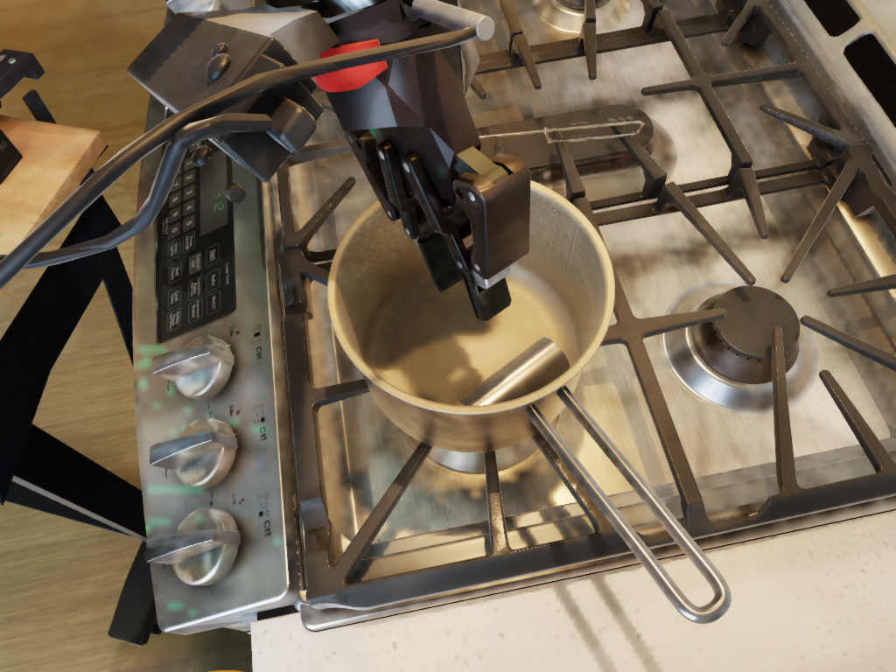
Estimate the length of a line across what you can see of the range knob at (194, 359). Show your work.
True size ≈ 5.1 cm
Edges: (176, 387), (213, 333)
Apparent size = √((213 − 176)² + (387 − 333)²) = 65 px
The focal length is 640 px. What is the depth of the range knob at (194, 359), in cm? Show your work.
Distance from the camera = focal length × true size / apparent size = 640 × 5.1 / 65 = 50.2 cm
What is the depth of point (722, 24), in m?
0.68
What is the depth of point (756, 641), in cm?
42.1
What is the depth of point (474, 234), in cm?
29.5
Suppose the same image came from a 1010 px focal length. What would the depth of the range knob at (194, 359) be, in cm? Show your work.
Distance from the camera = focal length × true size / apparent size = 1010 × 5.1 / 65 = 79.2 cm
